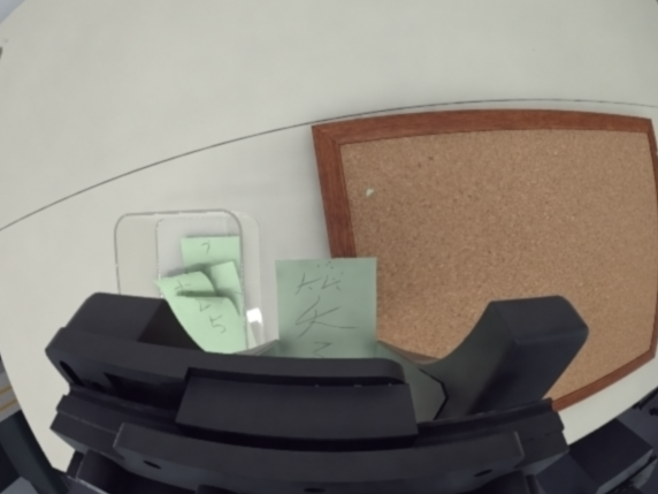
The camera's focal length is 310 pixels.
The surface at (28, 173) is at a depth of 23.9 centimeters.
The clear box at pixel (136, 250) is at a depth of 20.9 centimeters.
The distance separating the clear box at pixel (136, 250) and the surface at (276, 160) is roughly 13.2 centimeters.
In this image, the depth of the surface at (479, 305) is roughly 22.5 centimeters.
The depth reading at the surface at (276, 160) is 23.3 centimeters.
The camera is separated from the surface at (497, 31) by 21.5 centimeters.
